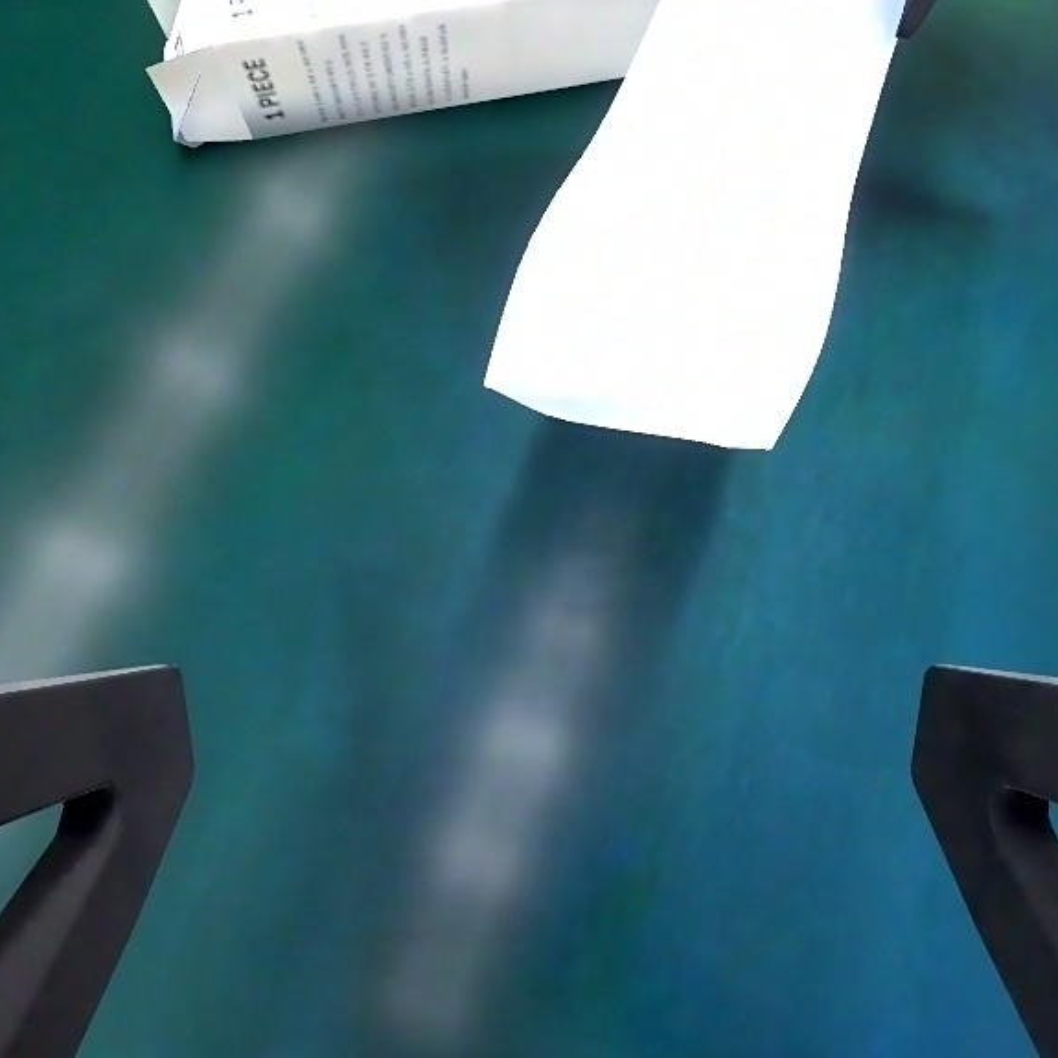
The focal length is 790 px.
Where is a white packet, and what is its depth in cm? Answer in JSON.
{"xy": [681, 271], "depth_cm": 13.3}
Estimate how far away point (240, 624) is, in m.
0.223
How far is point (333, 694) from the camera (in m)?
0.217
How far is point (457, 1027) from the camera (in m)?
0.193
